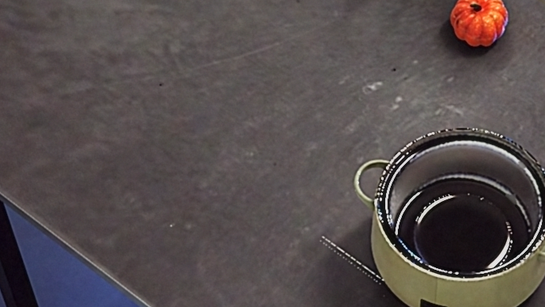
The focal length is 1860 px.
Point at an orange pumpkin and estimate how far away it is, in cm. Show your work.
Pixel: (478, 28)
Endpoints: (455, 5), (503, 32)
Span in pixels = sqrt((503 - 455)^2 + (32 - 5)^2) = 55 px
True span ≈ 8.1 cm
Depth = focal length * true span / span in pixels = 1860 * 8.1 / 55 = 273.9 cm
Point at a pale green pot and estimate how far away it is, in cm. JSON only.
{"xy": [457, 242], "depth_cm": 254.3}
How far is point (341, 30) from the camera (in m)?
2.790
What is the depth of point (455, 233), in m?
2.550
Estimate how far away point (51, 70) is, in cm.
273.5
